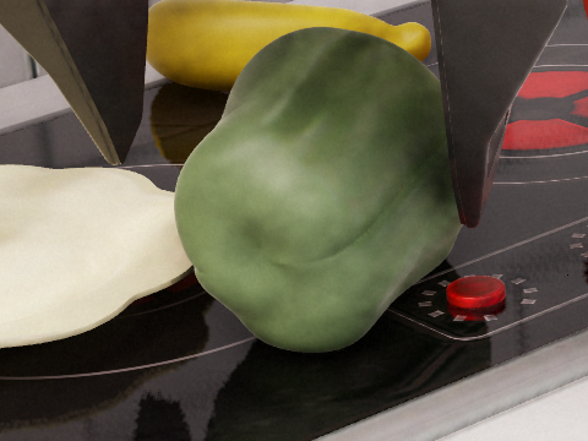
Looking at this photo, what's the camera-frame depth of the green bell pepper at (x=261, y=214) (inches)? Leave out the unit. 17.0
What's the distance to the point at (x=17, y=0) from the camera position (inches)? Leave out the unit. 17.1
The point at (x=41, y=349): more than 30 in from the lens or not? No.
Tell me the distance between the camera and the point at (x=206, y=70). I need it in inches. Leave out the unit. 22.6
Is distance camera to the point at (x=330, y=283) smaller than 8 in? No.
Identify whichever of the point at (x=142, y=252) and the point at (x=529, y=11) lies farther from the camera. point at (x=142, y=252)
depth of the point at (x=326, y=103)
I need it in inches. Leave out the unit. 17.6
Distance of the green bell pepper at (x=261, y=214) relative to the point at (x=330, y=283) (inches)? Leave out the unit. 0.7
